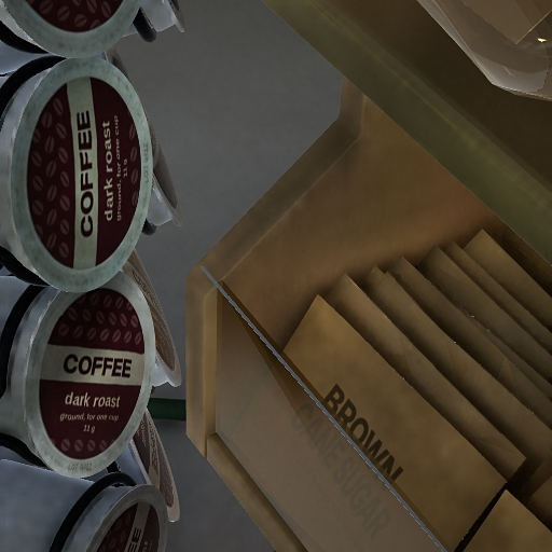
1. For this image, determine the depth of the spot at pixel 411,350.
34.6 cm
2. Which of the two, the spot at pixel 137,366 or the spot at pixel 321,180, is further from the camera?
the spot at pixel 137,366
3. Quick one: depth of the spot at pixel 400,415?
33.7 cm
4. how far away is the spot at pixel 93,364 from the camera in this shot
37.4 cm
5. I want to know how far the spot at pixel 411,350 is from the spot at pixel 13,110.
10.0 cm
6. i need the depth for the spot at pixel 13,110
32.3 cm
